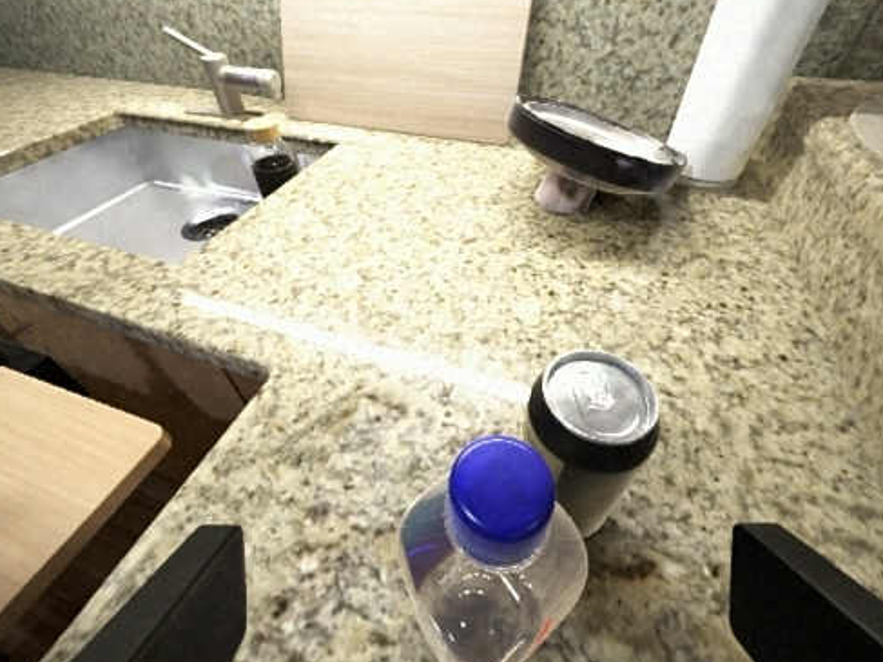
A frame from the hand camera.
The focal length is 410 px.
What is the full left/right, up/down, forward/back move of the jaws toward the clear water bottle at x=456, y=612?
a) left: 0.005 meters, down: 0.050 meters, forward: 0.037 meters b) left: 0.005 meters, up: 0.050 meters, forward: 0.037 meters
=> a)
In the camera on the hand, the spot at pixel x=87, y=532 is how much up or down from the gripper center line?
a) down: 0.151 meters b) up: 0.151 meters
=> a)
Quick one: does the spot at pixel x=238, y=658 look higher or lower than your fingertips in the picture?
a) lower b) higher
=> a)
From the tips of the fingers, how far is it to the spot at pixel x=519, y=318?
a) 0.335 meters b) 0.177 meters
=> a)
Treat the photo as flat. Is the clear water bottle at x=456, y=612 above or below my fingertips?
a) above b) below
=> b)
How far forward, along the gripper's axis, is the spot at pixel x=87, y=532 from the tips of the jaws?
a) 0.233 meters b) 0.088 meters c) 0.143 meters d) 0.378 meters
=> a)
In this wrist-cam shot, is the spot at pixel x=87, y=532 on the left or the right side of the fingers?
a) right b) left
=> b)
